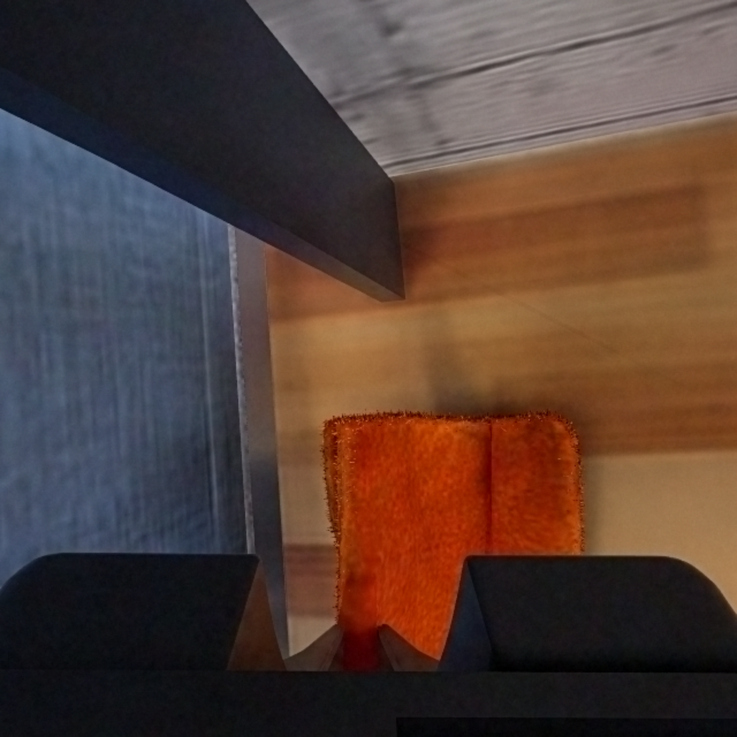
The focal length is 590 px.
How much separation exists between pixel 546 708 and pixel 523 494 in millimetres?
160

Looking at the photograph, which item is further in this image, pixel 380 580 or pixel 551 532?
pixel 551 532

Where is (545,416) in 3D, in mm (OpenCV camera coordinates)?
(56, 15, 188)

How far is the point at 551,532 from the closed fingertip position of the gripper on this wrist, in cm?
7.2

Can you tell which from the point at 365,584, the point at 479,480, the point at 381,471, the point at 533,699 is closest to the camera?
the point at 533,699

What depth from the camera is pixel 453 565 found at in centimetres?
20.2

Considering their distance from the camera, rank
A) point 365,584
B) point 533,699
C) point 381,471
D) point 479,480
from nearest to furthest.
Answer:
point 533,699, point 365,584, point 381,471, point 479,480

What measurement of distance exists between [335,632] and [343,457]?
1.84 inches

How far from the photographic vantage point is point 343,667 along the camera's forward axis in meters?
0.140

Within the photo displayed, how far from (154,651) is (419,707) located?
0.018 m

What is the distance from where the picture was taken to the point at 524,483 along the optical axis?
0.620 ft

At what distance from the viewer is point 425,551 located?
0.628 feet

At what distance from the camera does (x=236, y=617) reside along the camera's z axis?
0.139 feet

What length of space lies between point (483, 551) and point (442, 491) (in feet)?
0.100

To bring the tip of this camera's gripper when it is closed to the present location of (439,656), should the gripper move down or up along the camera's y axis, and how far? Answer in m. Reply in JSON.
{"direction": "down", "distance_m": 0.027}

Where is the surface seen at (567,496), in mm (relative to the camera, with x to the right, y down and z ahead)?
(61, 40, 183)

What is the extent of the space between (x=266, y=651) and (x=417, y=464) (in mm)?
142

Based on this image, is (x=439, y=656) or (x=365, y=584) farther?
(x=439, y=656)

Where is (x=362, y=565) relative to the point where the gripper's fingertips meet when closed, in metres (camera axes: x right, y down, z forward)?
(0.001, -0.017, 0.004)

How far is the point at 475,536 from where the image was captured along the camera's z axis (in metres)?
0.205

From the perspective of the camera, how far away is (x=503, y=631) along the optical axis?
4.2 centimetres

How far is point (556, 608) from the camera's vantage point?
0.043 m

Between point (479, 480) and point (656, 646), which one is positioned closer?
point (656, 646)

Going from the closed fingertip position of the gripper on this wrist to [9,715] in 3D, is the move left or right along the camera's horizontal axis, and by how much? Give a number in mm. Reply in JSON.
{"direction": "left", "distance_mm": 19}

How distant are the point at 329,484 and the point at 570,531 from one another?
0.078 m

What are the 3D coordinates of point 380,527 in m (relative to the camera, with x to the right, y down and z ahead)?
(0.003, 0.045, 0.168)

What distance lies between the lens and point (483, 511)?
0.668ft
